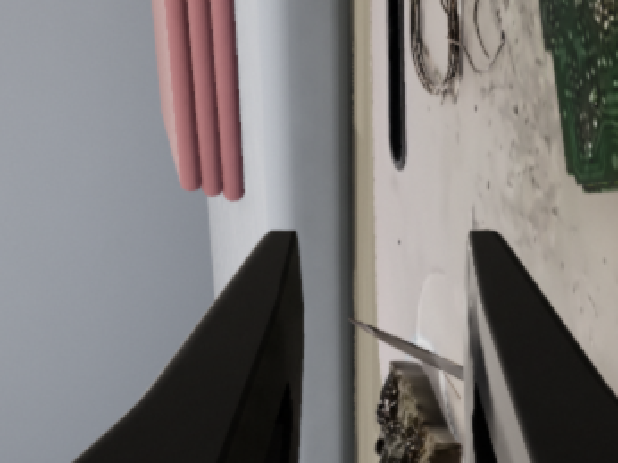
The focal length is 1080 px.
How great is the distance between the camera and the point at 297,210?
1.697m

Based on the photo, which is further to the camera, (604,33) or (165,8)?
(165,8)

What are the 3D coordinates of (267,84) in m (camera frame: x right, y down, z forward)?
(-0.063, -0.220, 1.615)

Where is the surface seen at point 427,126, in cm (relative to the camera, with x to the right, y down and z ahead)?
(4.3, -3.8, 38.3)

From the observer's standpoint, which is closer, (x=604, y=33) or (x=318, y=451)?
(x=604, y=33)

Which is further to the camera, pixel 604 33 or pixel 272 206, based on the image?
pixel 272 206

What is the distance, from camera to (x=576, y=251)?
0.870 feet

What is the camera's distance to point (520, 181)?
0.298 m

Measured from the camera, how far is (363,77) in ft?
5.159

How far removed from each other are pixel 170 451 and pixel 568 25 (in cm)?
18.0

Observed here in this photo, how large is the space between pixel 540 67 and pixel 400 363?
178 millimetres

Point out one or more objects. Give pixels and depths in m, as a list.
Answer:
- silver solder wire coil [454,47]: 0.336 m

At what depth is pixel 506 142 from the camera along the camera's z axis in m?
0.305

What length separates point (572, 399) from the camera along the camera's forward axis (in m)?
0.074

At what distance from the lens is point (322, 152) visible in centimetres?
166.2

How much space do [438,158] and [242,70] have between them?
1.509 meters

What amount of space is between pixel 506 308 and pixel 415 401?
12.63 inches

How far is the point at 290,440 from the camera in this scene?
101mm
